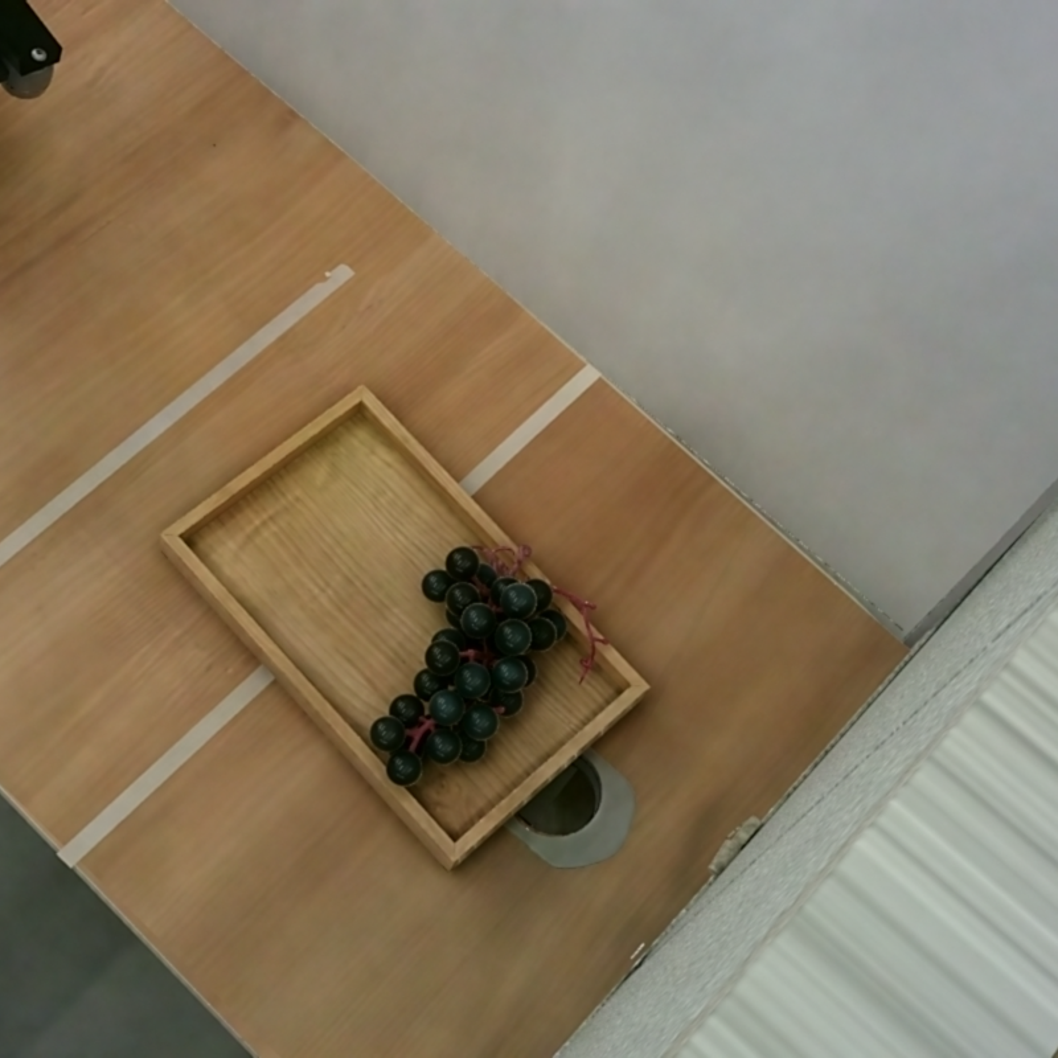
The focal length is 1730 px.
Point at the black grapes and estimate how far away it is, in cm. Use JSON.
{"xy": [451, 667], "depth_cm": 96.6}
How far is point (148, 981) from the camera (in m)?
1.65
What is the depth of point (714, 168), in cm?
89.2
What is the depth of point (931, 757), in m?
0.36
